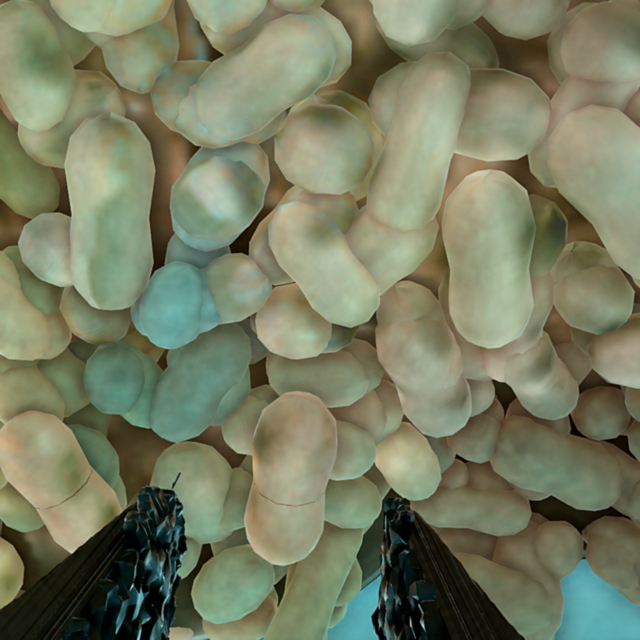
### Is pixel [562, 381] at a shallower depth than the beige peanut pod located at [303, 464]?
No.

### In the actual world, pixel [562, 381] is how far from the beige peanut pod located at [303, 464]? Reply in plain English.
Straight-line distance, pixel [562, 381] to the beige peanut pod located at [303, 464]: 5.6 cm.

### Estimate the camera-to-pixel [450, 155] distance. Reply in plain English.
Along the camera's viewing axis, pixel [450, 155] is 10.9 cm out.

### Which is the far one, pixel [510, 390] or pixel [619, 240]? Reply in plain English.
Between pixel [510, 390] and pixel [619, 240], the one lying at greater depth is pixel [510, 390].

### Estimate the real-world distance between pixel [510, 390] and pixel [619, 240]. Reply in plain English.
Pixel [619, 240] lies at a distance from pixel [510, 390] of about 5.6 cm.

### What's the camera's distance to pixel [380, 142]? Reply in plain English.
Pixel [380, 142] sits 11.5 cm from the camera.

